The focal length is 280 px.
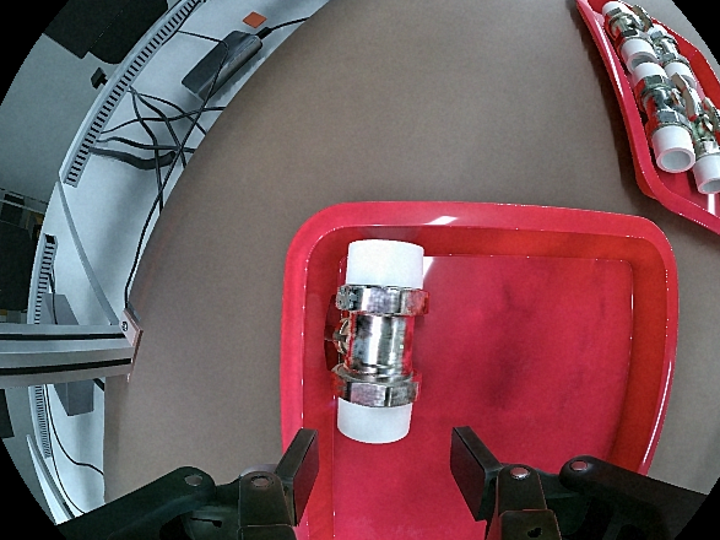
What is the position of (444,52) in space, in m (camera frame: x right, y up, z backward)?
(0.074, 0.195, -0.189)

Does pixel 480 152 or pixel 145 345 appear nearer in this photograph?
pixel 480 152

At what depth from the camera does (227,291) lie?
8.01 inches

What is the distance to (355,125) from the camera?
0.644 ft

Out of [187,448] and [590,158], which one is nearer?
[590,158]

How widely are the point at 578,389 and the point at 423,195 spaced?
172mm

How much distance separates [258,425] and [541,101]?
0.34 meters

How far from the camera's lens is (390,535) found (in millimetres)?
147

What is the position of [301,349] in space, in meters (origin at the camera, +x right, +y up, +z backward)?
(-0.033, -0.044, -0.149)

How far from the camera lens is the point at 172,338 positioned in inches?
8.43

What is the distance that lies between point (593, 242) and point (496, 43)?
0.669ft

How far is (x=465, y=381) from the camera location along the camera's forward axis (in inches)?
6.09

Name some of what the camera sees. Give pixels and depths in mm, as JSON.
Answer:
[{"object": "pipe fitting", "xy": [386, 266], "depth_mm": 129}]

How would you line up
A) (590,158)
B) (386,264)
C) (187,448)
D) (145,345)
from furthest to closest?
(145,345)
(187,448)
(590,158)
(386,264)

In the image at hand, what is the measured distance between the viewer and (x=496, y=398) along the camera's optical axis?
0.487ft

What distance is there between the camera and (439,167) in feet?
0.58

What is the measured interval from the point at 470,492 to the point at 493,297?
0.12 meters

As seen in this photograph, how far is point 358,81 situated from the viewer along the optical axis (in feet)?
0.66
